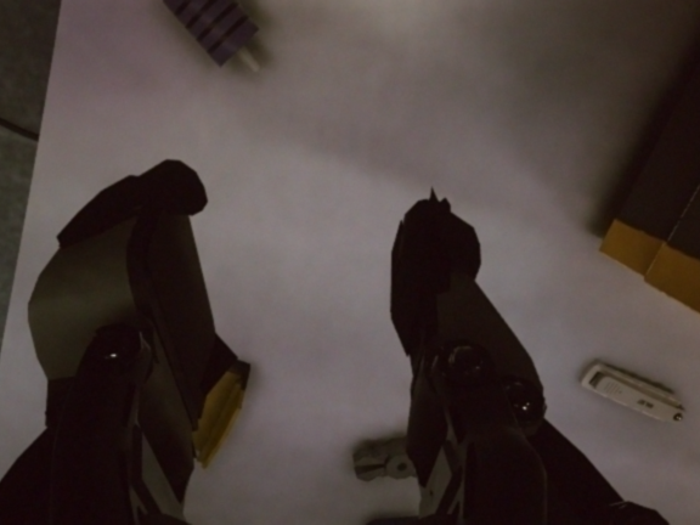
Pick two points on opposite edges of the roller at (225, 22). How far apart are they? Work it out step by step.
Physical size ≈ 2.2 cm
Opposite edges: (200, 45), (242, 8)
Size in the image = √((242 − 200)² + (45 − 8)²) = 56 px
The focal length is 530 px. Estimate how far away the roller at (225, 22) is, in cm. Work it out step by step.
Depth = focal length × physical size ÷ size in the image = 530 × 2.2 ÷ 56 = 20.8 cm
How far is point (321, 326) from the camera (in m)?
0.282
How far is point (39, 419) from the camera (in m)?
0.288
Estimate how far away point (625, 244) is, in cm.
24.3
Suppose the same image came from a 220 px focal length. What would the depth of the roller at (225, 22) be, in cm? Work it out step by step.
Depth = focal length × physical size ÷ size in the image = 220 × 2.2 ÷ 56 = 8.6 cm
